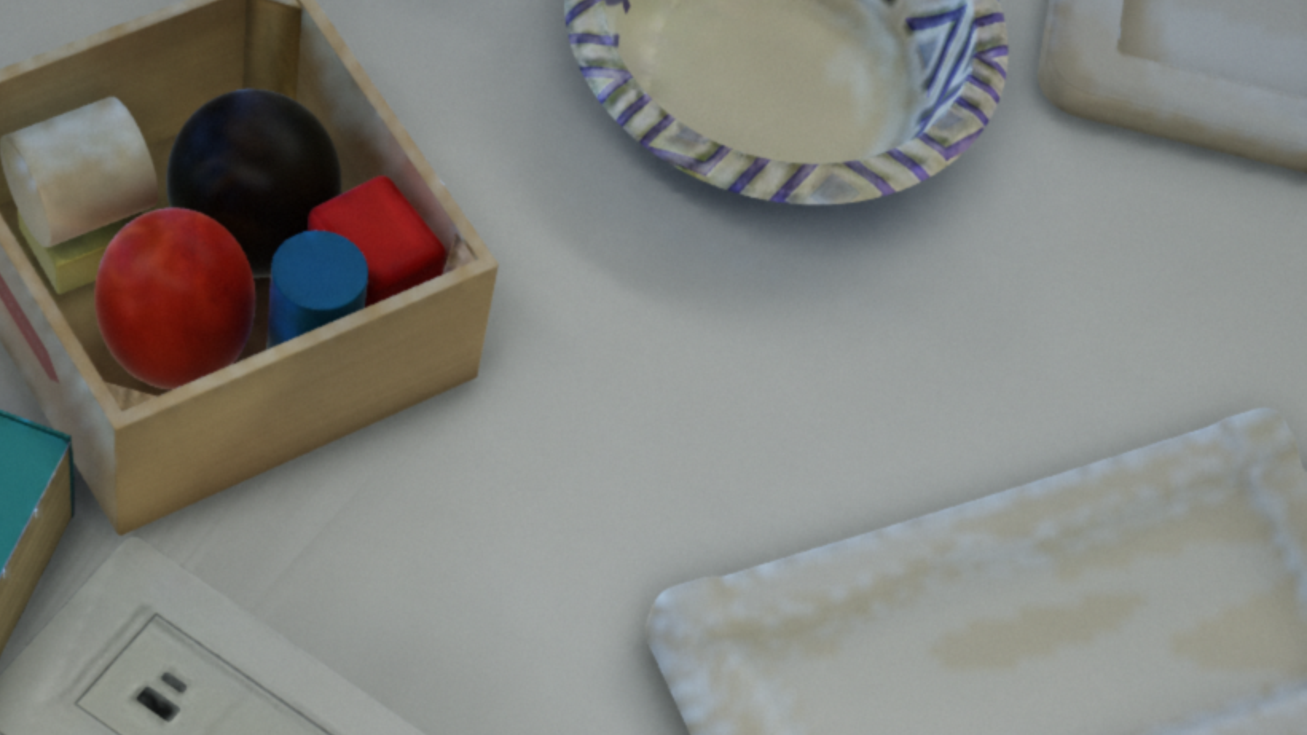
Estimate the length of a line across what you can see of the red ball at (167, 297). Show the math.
Real size: about 5.0 cm
Endpoints: (99, 327), (248, 263)
Apparent size = sqrt((248 - 99)^2 + (327 - 263)^2) = 162 px
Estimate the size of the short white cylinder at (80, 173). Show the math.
Real size: about 3.6 cm
Endpoints: (59, 116), (100, 226)
Apparent size = sqrt((100 - 59)^2 + (226 - 116)^2) = 117 px
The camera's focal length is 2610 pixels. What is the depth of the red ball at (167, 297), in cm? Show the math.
Depth = focal length * real size / apparent size = 2610 * 5.0 / 162 = 80.6 cm
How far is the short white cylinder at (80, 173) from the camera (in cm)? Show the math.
Depth = focal length * real size / apparent size = 2610 * 3.6 / 117 = 80.3 cm
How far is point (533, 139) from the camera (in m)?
0.895
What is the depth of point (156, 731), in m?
0.784
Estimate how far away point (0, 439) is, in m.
0.772
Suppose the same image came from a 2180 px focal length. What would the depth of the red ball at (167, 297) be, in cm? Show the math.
Depth = focal length * real size / apparent size = 2180 * 5.0 / 162 = 67.3 cm
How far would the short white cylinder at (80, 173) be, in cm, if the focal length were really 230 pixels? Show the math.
Depth = focal length * real size / apparent size = 230 * 3.6 / 117 = 7.1 cm
